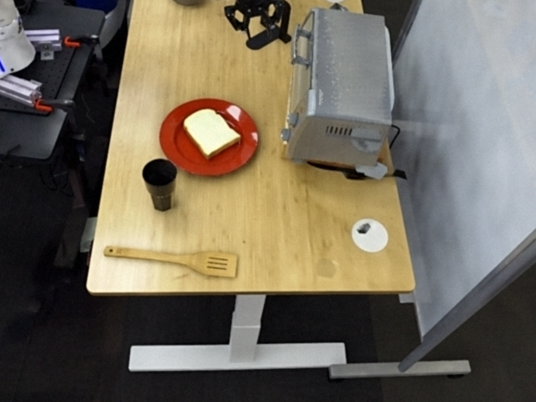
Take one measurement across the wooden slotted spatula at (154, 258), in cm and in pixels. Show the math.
Physical span ≈ 29.7 cm
Opposite edges: (104, 255), (236, 265)
Apparent span = √((236 − 104)² + (265 − 255)²) = 132 px
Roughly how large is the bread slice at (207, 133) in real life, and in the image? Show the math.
Physical span ≈ 10.6 cm
Opposite edges: (194, 144), (224, 120)
Apparent span = √((224 − 194)² + (144 − 120)²) = 38 px
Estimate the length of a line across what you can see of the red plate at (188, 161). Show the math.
Physical span ≈ 25.7 cm
Opposite edges: (159, 137), (258, 137)
Apparent span = 258 − 159 = 99 px
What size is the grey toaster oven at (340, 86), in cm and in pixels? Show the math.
Physical span ≈ 41.3 cm
Opposite edges: (332, 162), (349, 11)
Apparent span = √((349 − 332)² + (162 − 11)²) = 152 px
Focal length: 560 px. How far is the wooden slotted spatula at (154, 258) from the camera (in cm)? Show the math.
Distance = focal length × physical span ÷ apparent span = 560 × 29.7 ÷ 132 = 126.0 cm
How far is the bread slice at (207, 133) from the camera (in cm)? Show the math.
Distance = focal length × physical span ÷ apparent span = 560 × 10.6 ÷ 38 = 156.2 cm
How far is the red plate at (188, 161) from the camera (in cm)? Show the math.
Distance = focal length × physical span ÷ apparent span = 560 × 25.7 ÷ 99 = 145.4 cm
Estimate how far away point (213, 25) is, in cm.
174.7
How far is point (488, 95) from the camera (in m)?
1.431
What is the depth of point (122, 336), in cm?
193.4
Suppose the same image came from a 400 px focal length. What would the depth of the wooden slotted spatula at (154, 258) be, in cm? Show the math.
Distance = focal length × physical span ÷ apparent span = 400 × 29.7 ÷ 132 = 90.0 cm
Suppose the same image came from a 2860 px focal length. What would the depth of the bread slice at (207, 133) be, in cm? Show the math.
Distance = focal length × physical span ÷ apparent span = 2860 × 10.6 ÷ 38 = 797.8 cm
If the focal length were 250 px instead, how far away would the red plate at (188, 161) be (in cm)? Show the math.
Distance = focal length × physical span ÷ apparent span = 250 × 25.7 ÷ 99 = 64.9 cm
